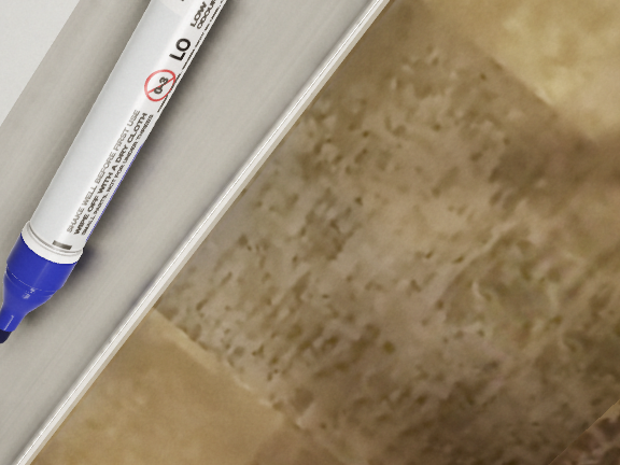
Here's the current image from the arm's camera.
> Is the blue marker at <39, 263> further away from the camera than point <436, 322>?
No.
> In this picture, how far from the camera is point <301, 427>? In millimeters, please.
1186 millimeters from the camera.
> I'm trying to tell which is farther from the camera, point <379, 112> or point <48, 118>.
I think point <379, 112>.
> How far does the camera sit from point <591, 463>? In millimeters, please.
Approximately 1109 millimeters.
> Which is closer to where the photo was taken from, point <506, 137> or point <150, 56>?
The nearer one is point <150, 56>.
